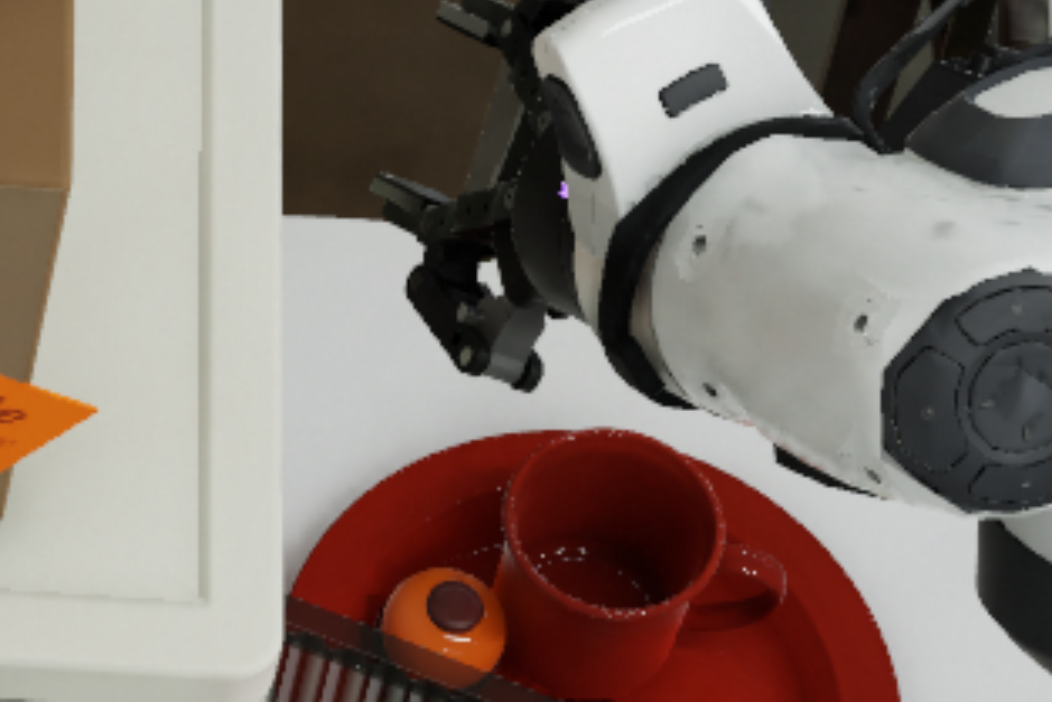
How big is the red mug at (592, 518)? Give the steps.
True span ≈ 10.3 cm
Opposite edges: (550, 440), (668, 658)
Span in the image = √((668 - 550)² + (658 - 440)²) = 248 px
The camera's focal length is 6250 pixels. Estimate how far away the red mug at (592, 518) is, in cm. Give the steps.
Distance = focal length · true span / span in the image = 6250 · 10.3 / 248 = 259.6 cm
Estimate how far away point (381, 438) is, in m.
2.634
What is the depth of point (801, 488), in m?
2.659
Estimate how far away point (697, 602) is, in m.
2.611
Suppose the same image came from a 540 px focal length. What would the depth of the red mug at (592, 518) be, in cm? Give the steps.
Distance = focal length · true span / span in the image = 540 · 10.3 / 248 = 22.4 cm
